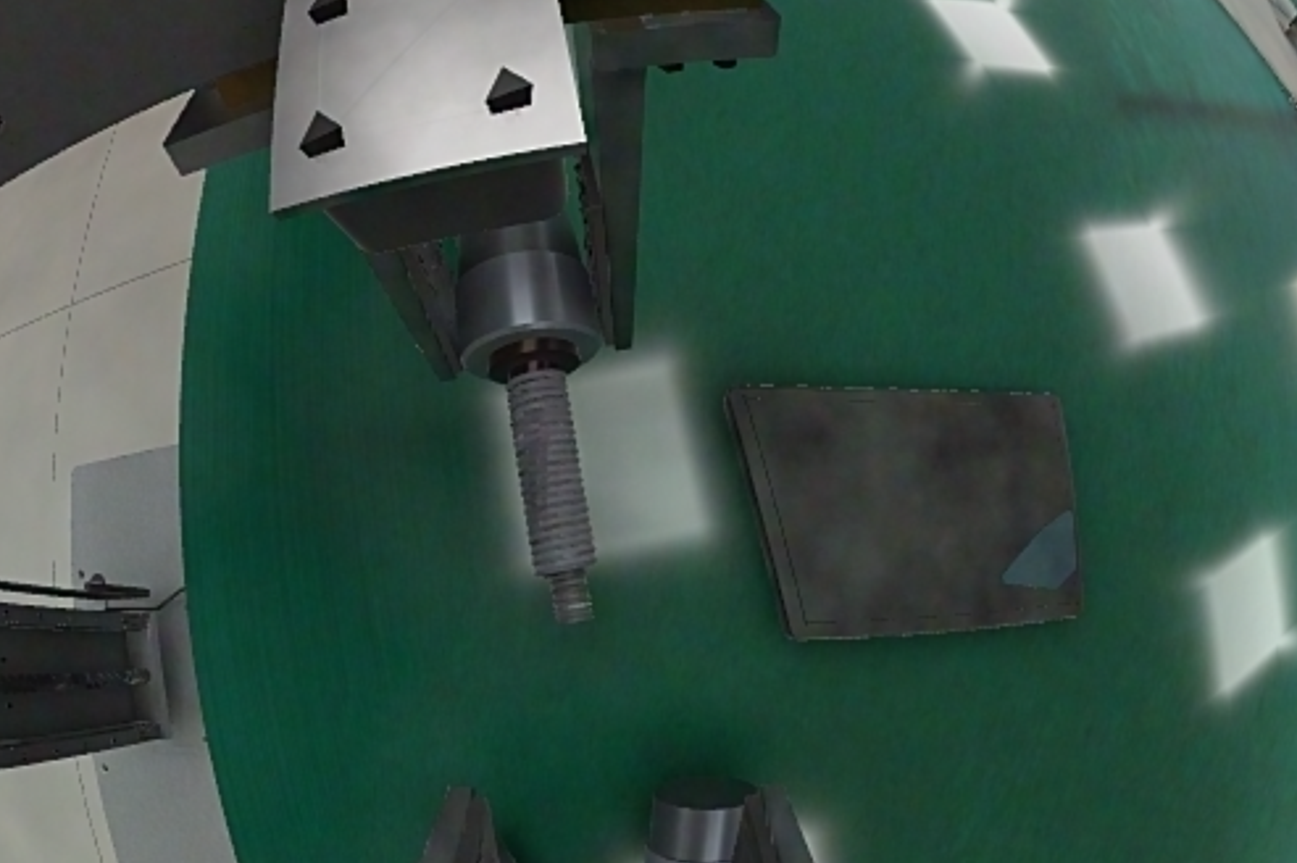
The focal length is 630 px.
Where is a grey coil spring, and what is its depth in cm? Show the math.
Position in the image: (527, 395)
Endpoints: (533, 371), (566, 570)
Apparent span = sqrt((566 - 533)^2 + (570 - 371)^2) = 202 px
Physical span ≈ 4.2 cm
Distance = focal length * physical span / apparent span = 630 * 4.2 / 202 = 13.1 cm
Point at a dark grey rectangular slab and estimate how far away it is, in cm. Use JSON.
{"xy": [958, 482], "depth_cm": 17.6}
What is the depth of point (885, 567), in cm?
16.9
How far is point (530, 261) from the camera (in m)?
0.129
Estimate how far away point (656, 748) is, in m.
0.164
